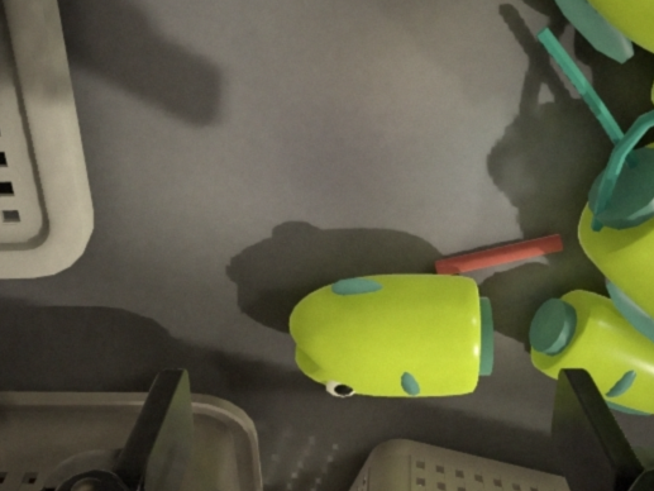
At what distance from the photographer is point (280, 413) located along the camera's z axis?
0.30 m

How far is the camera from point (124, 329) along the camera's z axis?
27.2cm

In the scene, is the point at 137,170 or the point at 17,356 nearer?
the point at 137,170

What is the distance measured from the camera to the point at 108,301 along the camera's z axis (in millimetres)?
264

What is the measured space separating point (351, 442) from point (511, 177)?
145mm

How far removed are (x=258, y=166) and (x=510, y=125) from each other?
3.26 inches

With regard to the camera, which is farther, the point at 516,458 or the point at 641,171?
the point at 516,458

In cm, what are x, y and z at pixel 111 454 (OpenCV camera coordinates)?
(-4.2, 4.1, 13.5)

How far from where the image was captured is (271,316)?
26.6 centimetres

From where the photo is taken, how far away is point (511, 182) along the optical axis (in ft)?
0.75

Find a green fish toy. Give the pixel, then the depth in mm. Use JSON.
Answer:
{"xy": [404, 338], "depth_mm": 224}

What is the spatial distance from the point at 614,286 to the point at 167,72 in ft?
0.51

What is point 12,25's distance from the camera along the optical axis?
0.595ft

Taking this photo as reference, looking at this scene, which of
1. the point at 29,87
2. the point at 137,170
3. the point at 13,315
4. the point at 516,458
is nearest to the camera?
the point at 29,87

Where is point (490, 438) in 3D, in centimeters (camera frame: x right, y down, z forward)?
(7.3, 8.6, 30.3)

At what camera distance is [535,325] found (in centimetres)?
25.3

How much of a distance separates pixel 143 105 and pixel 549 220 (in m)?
0.14

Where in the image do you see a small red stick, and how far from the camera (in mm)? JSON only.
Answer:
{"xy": [533, 251], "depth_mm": 239}

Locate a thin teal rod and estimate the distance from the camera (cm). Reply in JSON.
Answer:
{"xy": [587, 93], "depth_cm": 19.6}

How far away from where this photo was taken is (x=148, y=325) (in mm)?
271
